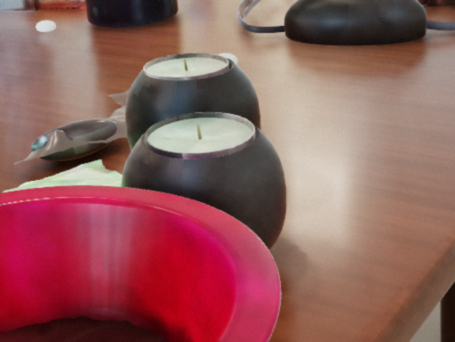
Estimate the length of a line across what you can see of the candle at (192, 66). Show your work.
Real span ≈ 4.1 cm
Edge pixels: (143, 69), (229, 64)
Apparent span = √((229 − 143)² + (69 − 64)²) = 86 px
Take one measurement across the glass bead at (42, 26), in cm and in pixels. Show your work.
Real span ≈ 1.8 cm
Edge pixels: (35, 26), (55, 26)
Apparent span = 55 − 35 = 20 px
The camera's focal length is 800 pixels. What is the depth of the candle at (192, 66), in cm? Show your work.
Depth = focal length × real span ÷ apparent span = 800 × 4.1 ÷ 86 = 38.1 cm
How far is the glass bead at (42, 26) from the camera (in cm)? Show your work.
Depth = focal length × real span ÷ apparent span = 800 × 1.8 ÷ 20 = 72.0 cm
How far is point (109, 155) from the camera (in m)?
0.439
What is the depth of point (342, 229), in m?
0.342
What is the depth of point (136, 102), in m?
0.365
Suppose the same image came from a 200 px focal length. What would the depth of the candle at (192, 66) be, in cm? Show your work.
Depth = focal length × real span ÷ apparent span = 200 × 4.1 ÷ 86 = 9.5 cm
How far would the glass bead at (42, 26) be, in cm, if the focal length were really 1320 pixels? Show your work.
Depth = focal length × real span ÷ apparent span = 1320 × 1.8 ÷ 20 = 118.8 cm
